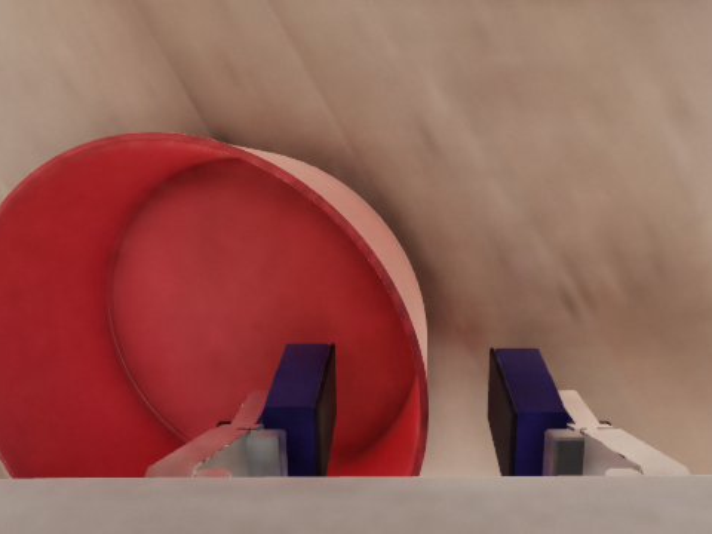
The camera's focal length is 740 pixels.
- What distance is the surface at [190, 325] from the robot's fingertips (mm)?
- 77 mm
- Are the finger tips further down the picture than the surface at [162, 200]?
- Yes
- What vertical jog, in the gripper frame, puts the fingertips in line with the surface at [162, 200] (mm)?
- Up by 35 mm
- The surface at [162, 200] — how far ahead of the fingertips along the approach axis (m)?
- 0.044 m
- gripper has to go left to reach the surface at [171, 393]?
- Yes
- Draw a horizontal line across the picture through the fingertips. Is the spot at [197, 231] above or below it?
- Above
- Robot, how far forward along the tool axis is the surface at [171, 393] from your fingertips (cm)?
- 4.5 cm
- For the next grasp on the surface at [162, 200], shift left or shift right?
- Left
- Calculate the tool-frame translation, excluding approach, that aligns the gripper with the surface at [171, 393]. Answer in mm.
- Left by 72 mm; down by 25 mm
